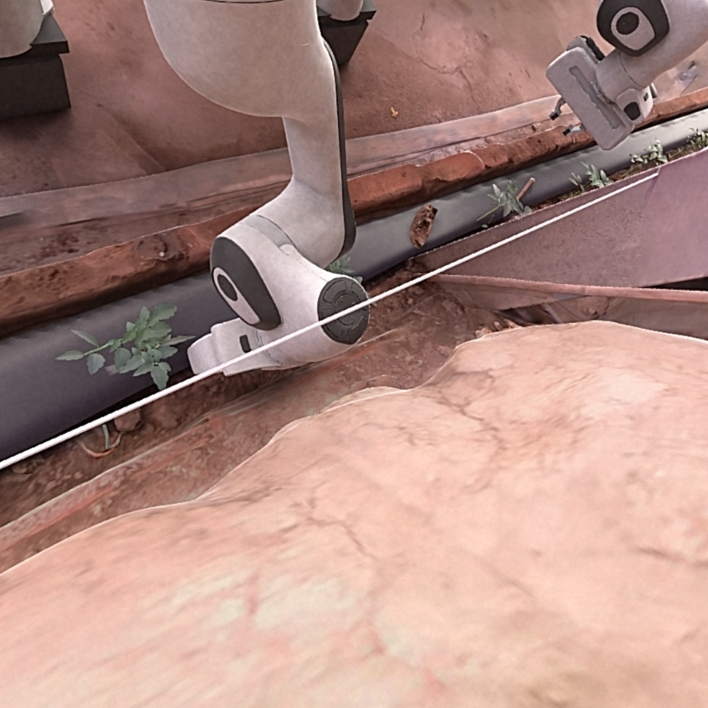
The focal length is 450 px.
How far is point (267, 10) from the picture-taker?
0.878 ft

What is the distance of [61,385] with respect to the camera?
1.924 ft

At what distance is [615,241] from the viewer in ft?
1.750

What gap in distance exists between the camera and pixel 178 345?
0.654 meters

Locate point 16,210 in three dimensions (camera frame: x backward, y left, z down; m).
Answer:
(-0.697, 0.504, -0.217)

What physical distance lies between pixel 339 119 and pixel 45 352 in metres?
0.464

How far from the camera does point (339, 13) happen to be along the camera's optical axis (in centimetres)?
89.3

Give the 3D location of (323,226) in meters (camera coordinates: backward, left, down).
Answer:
(-0.495, 0.033, -0.141)

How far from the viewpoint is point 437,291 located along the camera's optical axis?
0.835 m

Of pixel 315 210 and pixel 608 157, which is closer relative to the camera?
pixel 315 210

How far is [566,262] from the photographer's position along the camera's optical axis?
598mm

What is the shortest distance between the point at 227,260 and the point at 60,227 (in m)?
0.436

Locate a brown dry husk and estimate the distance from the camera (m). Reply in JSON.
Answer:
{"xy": [420, 228], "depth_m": 0.863}

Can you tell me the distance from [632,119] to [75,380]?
992mm

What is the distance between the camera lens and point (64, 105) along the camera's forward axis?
2.521 feet

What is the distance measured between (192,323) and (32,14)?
1.557 feet

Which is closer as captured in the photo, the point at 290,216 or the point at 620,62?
the point at 290,216

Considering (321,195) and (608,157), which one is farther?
(608,157)

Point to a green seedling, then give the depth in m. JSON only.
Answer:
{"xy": [136, 331], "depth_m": 0.551}

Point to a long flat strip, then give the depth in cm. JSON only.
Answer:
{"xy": [112, 208], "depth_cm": 75.5}
